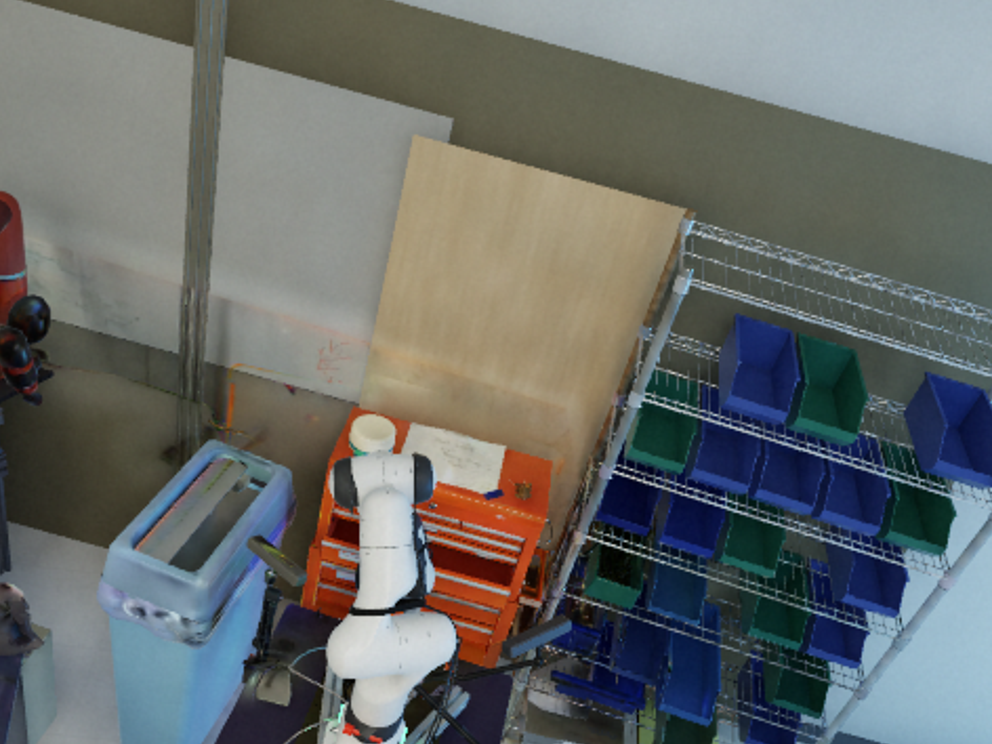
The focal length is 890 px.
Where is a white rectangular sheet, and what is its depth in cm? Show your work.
Position in the image: (457, 459)
Edge pixels: (403, 446), (500, 474)
Span in pixels = sqrt((500 - 403)**2 + (474 - 446)**2) = 101 px
Actual span ~ 27.9 cm
Depth = focal length * actual span / span in pixels = 890 * 27.9 / 101 = 245.9 cm
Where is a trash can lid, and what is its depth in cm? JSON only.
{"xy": [219, 572], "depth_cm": 216.3}
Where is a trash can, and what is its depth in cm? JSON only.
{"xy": [152, 698], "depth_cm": 238.9}
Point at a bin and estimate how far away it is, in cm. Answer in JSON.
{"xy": [757, 383], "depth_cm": 221.8}
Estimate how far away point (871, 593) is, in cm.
237.1
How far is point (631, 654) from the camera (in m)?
2.600
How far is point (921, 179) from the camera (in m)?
2.073
